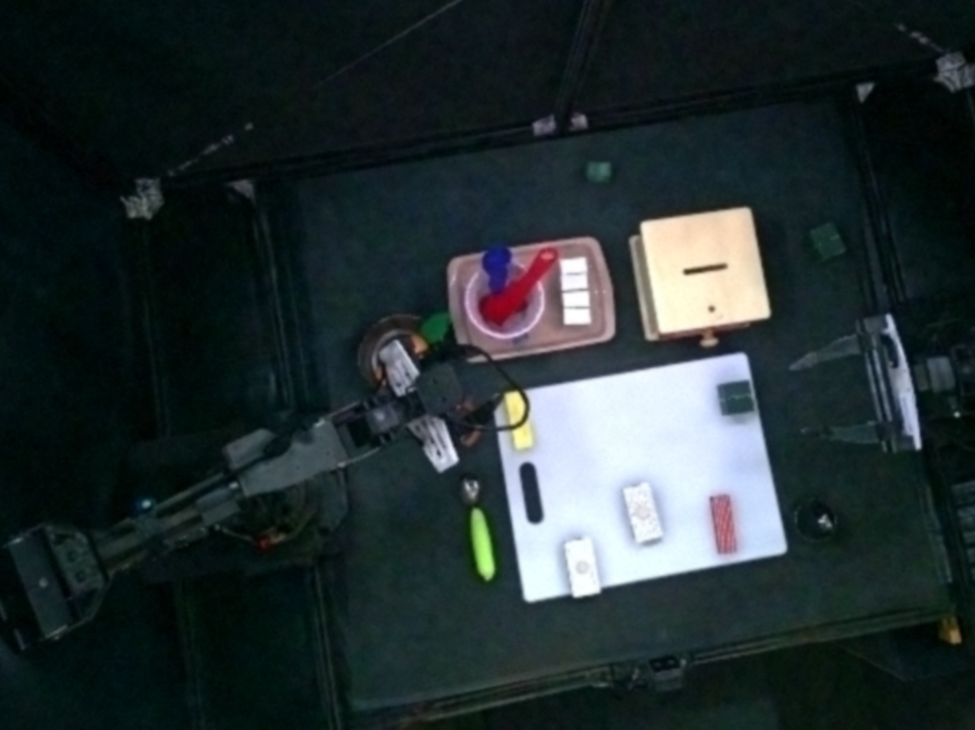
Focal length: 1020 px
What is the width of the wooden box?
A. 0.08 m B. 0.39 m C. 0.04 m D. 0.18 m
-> D
